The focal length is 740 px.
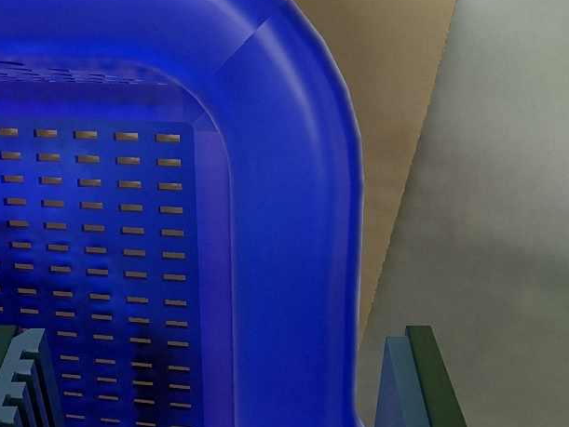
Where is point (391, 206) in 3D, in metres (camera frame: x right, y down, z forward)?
(0.030, -0.002, 0.208)

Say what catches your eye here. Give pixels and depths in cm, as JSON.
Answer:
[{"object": "blue plastic basket", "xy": [264, 186], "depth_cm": 9.4}]

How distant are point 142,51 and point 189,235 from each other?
0.406 feet

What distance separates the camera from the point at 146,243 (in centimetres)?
21.5

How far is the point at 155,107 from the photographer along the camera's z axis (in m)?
0.200

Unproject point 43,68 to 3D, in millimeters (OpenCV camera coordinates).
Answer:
(-41, -25, 124)

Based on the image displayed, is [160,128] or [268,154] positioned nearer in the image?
[268,154]

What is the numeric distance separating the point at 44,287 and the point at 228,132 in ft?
0.497

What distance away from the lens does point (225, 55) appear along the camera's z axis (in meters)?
0.089

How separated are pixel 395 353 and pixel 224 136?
3.8 centimetres

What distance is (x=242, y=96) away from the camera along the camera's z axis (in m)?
0.091

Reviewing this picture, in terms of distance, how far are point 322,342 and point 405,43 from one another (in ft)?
0.373

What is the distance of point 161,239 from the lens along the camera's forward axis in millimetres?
214

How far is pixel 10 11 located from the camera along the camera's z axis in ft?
0.299

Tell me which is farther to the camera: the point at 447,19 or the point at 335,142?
the point at 447,19

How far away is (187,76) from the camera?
0.301 feet

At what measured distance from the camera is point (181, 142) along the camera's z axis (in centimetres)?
20.3

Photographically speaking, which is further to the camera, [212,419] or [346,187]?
[212,419]
